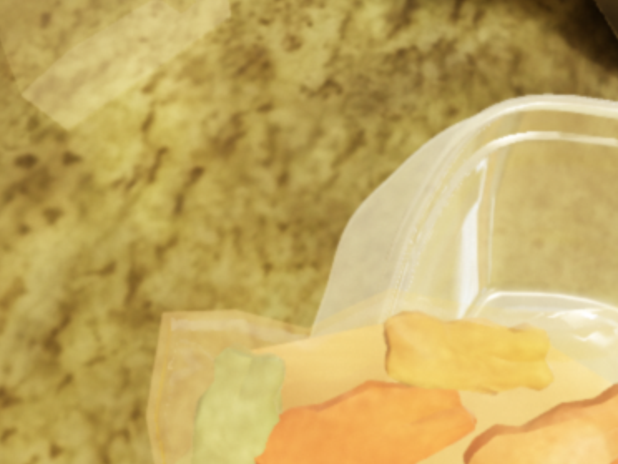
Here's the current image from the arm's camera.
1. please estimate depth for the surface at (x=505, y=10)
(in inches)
13.6
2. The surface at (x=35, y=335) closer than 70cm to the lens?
yes
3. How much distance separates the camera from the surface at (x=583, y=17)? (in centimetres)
34.4
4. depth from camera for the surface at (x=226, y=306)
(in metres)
0.292
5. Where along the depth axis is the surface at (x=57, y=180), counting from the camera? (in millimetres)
315
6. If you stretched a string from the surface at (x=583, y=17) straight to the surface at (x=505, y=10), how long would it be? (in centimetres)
3.6
